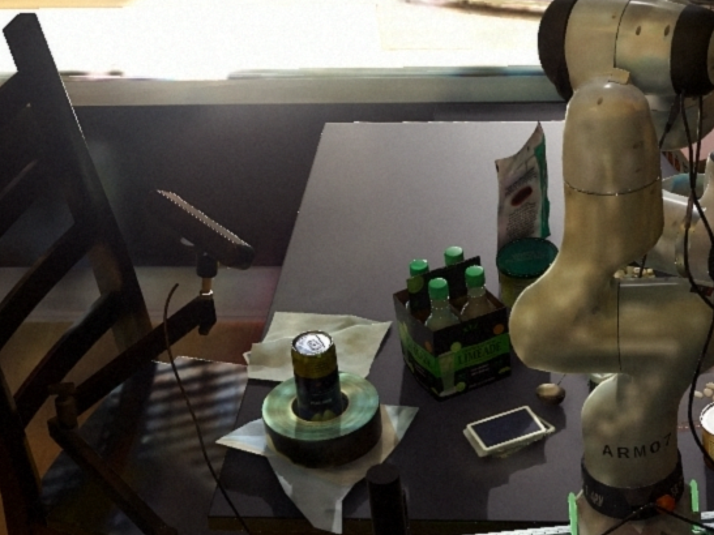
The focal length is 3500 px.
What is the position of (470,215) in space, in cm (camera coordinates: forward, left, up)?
(501.7, -16.3, 7.4)

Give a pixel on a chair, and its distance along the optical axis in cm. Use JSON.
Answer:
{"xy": [67, 525], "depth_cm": 499.4}

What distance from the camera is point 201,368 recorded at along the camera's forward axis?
17.278 ft

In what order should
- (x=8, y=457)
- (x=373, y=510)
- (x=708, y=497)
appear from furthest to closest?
(x=8, y=457) > (x=708, y=497) > (x=373, y=510)

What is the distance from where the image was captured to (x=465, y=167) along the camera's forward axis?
16.813 ft

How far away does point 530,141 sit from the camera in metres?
4.791

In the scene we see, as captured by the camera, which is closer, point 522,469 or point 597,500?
point 597,500

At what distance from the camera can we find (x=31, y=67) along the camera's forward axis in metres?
5.025

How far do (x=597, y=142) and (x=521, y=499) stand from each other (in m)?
0.750

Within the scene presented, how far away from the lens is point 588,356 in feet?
13.038

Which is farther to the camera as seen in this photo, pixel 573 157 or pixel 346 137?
pixel 346 137

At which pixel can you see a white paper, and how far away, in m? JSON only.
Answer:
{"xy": [319, 500], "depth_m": 4.483}

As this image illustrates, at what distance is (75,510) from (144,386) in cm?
29.6

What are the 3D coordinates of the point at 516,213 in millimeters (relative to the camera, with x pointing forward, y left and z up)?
(4818, -219, 75)

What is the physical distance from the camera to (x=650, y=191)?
3.892 meters

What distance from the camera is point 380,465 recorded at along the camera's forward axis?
3601 mm

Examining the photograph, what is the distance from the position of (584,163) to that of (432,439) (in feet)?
2.652

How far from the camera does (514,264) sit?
4787 millimetres

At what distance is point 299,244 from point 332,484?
0.578 m
